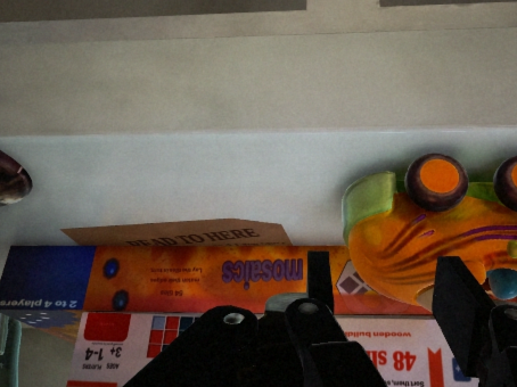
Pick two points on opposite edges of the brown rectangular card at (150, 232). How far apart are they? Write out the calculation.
Physical size ≈ 15.9 cm
Endpoints: (64, 232), (285, 232)
Size in the image = 285 − 64 = 221 px
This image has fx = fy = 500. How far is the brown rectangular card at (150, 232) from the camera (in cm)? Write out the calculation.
Distance = focal length × physical size / size in the image = 500 × 15.9 / 221 = 36.0 cm
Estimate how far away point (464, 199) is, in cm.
24.5
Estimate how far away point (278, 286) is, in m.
0.351
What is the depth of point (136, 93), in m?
0.251
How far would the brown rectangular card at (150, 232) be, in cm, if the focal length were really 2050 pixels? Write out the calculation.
Distance = focal length × physical size / size in the image = 2050 × 15.9 / 221 = 147.5 cm
